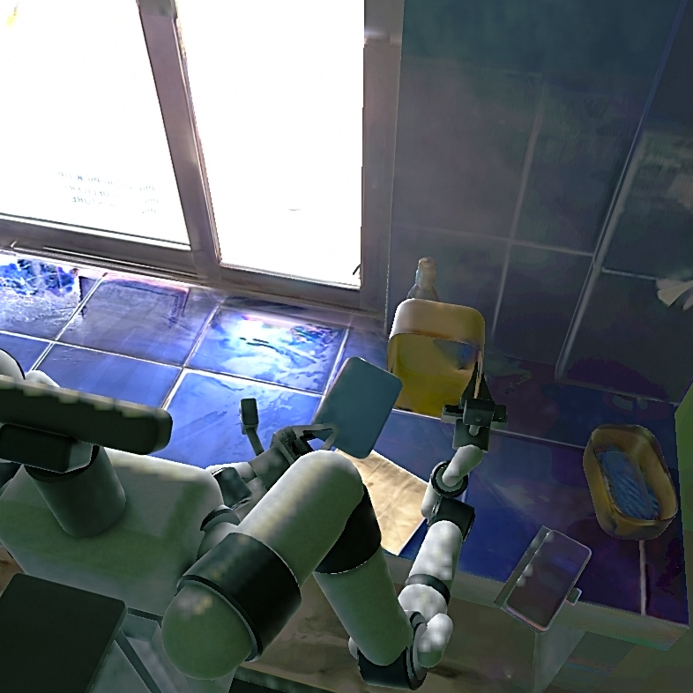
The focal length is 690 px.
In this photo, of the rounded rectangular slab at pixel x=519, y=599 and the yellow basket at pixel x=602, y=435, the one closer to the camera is the rounded rectangular slab.
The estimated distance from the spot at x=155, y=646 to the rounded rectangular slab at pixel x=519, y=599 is 61 centimetres.
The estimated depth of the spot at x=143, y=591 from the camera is 61 centimetres.
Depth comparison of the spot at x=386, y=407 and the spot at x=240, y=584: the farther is the spot at x=386, y=407.
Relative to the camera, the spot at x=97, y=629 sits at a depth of 57 centimetres.
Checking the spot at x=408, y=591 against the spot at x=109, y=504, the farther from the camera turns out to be the spot at x=408, y=591.
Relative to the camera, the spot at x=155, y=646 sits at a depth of 66 centimetres.
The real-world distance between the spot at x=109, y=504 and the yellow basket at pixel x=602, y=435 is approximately 92 centimetres.
